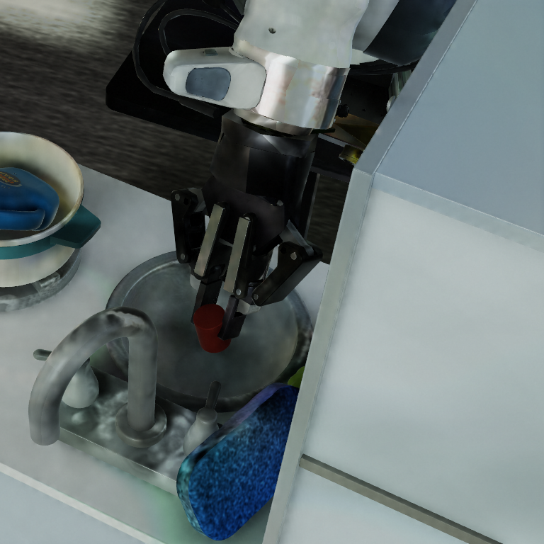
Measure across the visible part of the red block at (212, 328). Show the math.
Physical size ≈ 4.0 cm
Opposite edges: (206, 304), (218, 352)
Size in the image = √((218 - 206)² + (352 - 304)²) = 49 px
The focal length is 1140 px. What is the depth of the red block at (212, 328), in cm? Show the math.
Distance from the camera = focal length · physical size / size in the image = 1140 · 4.0 / 49 = 93.1 cm
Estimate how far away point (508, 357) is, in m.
0.525
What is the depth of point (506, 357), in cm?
52.6
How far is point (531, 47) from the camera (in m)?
0.552
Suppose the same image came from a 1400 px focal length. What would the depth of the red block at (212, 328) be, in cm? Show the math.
Distance from the camera = focal length · physical size / size in the image = 1400 · 4.0 / 49 = 114.3 cm
